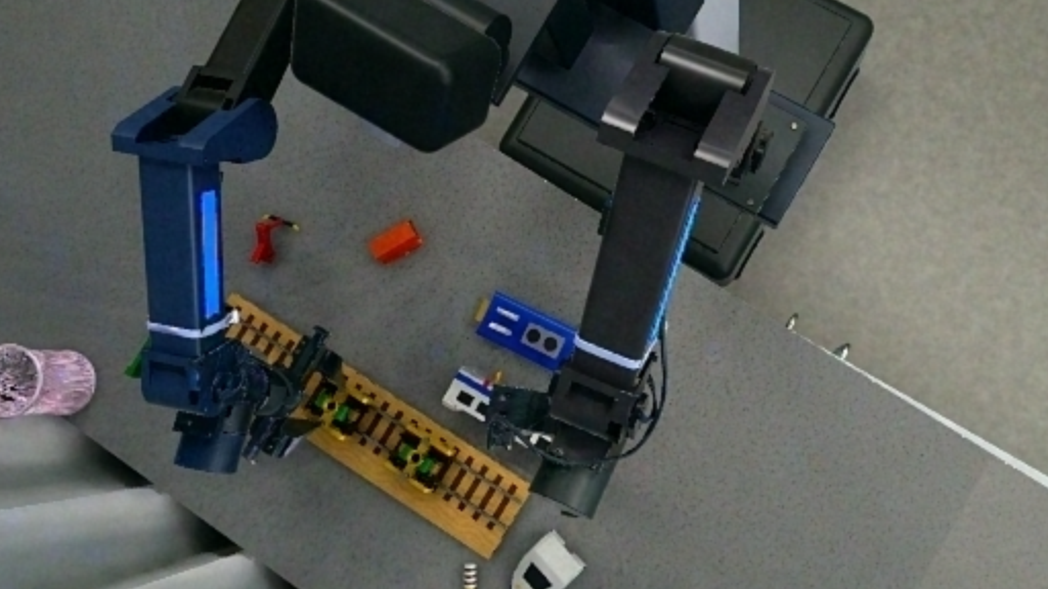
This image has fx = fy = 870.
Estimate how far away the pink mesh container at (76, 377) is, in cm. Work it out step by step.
Physical span ≈ 8.2 cm
Edges: (34, 350), (34, 415)
Span in pixels = 415 - 350 = 65 px
Distance = focal length · physical span / span in pixels = 870 · 8.2 / 65 = 109.8 cm
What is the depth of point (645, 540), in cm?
107.2
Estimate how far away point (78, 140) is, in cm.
120.5
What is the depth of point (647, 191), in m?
0.558
